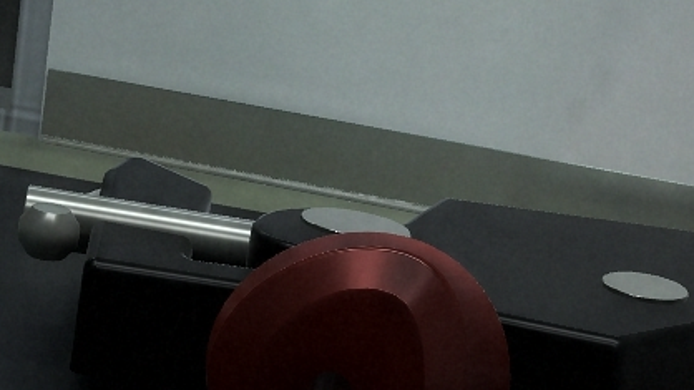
Query: whats closer to the camera the spot at pixel (x=15, y=297) or the spot at pixel (x=371, y=241)
Reply in plain English.
Result: The spot at pixel (x=15, y=297) and the spot at pixel (x=371, y=241) differ in depth, and the closer of them is the spot at pixel (x=371, y=241).
Query: What distance is the spot at pixel (x=684, y=284) from the camera at? I need it in cm. Reply in plain English.
Result: Along the camera's viewing axis, the spot at pixel (x=684, y=284) is 31.7 cm out.
Query: What's the distance from my viewpoint to the spot at pixel (x=464, y=377)? I need it in cm. Reply in plain English.
Result: In this image, the depth of the spot at pixel (x=464, y=377) is roughly 28.3 cm.
Query: How far back from the lens is the spot at pixel (x=248, y=264)? I need it in cm. Reply in plain English.
Result: The distance from the camera to the spot at pixel (x=248, y=264) is 31.0 cm.
Query: the depth at the spot at pixel (x=239, y=233)? I need it in cm. Reply in plain English.
Result: The estimated depth of the spot at pixel (x=239, y=233) from the camera is 31.4 cm.
Query: Length of the straight line joining the spot at pixel (x=15, y=297) and the spot at pixel (x=248, y=264)? I need it in cm. Reply in plain English.
Result: The segment joining the spot at pixel (x=15, y=297) and the spot at pixel (x=248, y=264) has a length of 4.1 cm.
Query: What's the distance from my viewpoint to the spot at pixel (x=427, y=377)? I need it in cm. Reply in plain English.
Result: Judging by eye, the spot at pixel (x=427, y=377) is 28.1 cm from the camera.
